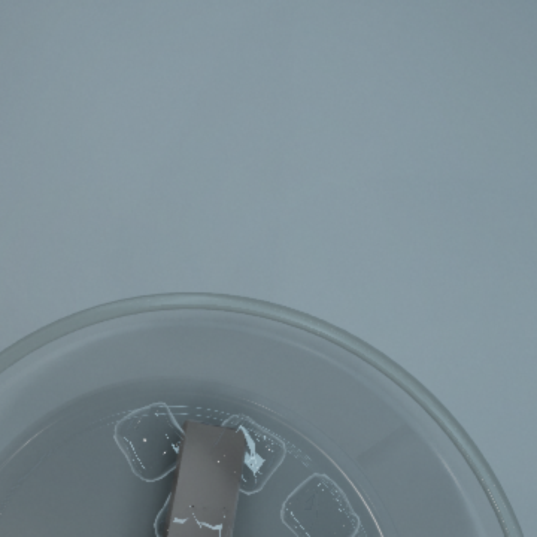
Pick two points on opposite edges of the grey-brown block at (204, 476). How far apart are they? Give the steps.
Physical span: about 1.8 cm
Edge pixels: (174, 472), (238, 482)
Apparent span = sqrt((238 - 174)^2 + (482 - 472)^2) = 65 px
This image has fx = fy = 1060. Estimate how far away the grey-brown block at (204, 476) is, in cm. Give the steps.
Distance from the camera = focal length * physical span / apparent span = 1060 * 1.8 / 65 = 29.4 cm
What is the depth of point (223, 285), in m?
0.33
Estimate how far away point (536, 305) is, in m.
0.33
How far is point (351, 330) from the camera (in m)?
0.33
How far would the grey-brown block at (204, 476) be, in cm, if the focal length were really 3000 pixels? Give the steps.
Distance from the camera = focal length * physical span / apparent span = 3000 * 1.8 / 65 = 83.1 cm
